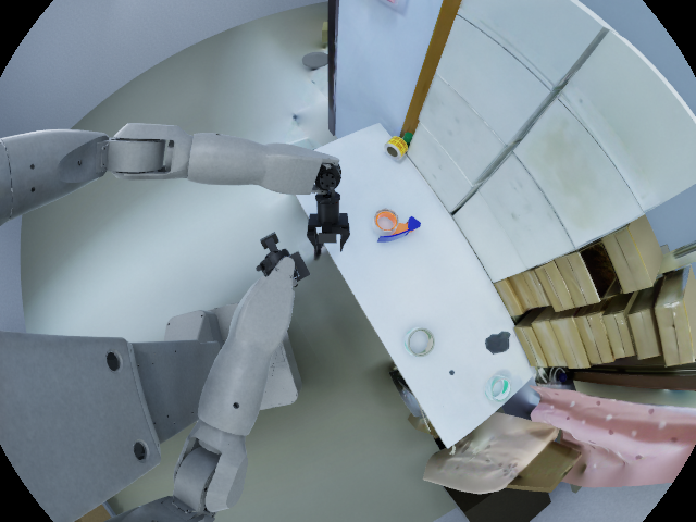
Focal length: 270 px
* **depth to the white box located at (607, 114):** 10 inches
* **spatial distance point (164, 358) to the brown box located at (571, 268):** 37 inches
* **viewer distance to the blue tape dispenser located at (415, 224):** 34 inches
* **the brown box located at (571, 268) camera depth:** 20 inches
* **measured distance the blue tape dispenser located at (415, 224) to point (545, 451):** 41 inches
